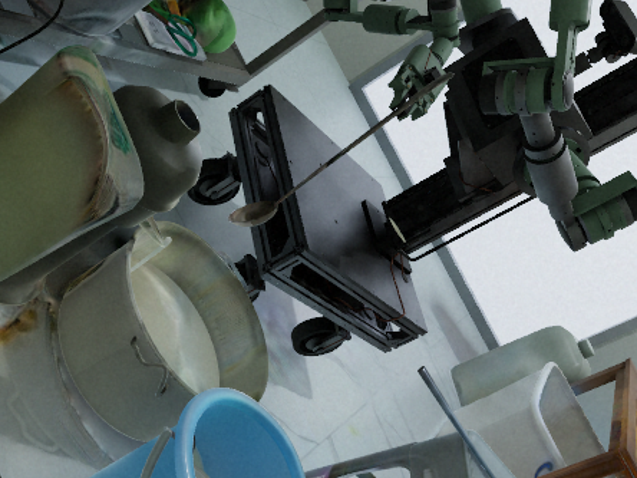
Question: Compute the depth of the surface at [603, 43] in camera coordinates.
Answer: 1.8 m

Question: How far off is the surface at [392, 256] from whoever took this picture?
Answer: 2.2 m

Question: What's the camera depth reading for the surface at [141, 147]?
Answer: 1.2 m

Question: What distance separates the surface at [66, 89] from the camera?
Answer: 1.1 m

